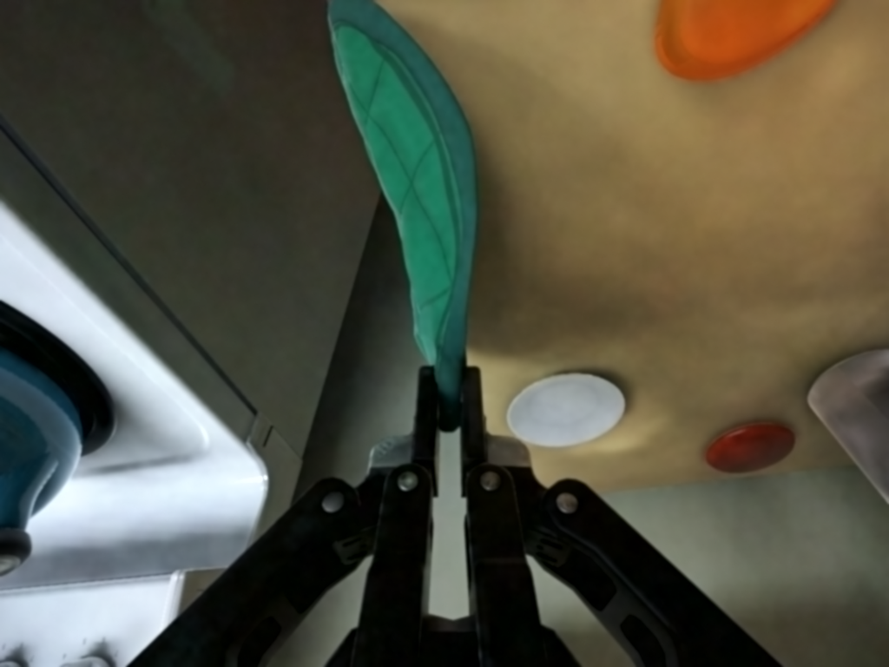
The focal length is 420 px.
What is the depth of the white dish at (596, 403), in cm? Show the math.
Real size ≈ 9.3 cm
Edges: (508, 421), (623, 398)
Size in pixels = √((623 - 508)² + (421 - 398)²) = 117 px
Depth = focal length × real size / size in pixels = 420 × 9.3 / 117 = 33.4 cm
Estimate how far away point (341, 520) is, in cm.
9.9
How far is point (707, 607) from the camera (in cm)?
8.5
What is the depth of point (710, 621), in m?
0.08
